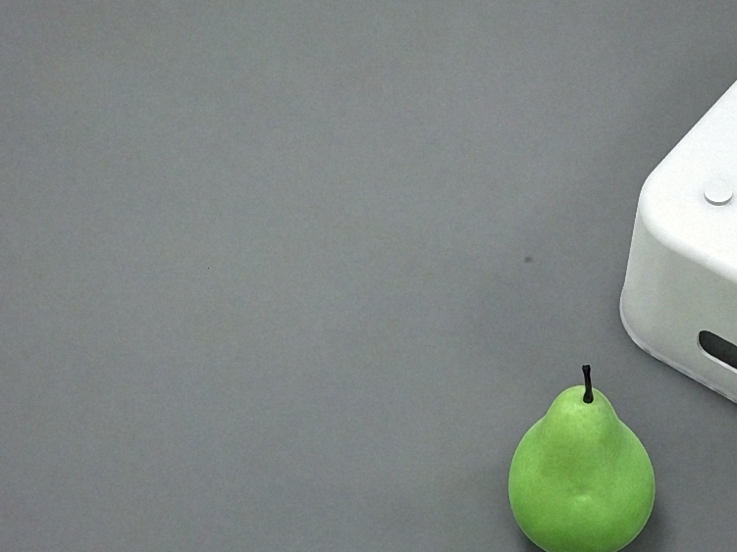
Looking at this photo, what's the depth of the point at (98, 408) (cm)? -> ~111.6 cm.
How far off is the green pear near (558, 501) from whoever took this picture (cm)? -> ~99.6 cm.
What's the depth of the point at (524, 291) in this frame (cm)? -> ~114.1 cm.
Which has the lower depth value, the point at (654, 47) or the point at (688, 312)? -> The point at (688, 312).
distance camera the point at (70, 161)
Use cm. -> ~122.6 cm.
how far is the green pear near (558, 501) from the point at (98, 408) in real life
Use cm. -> ~26.3 cm.
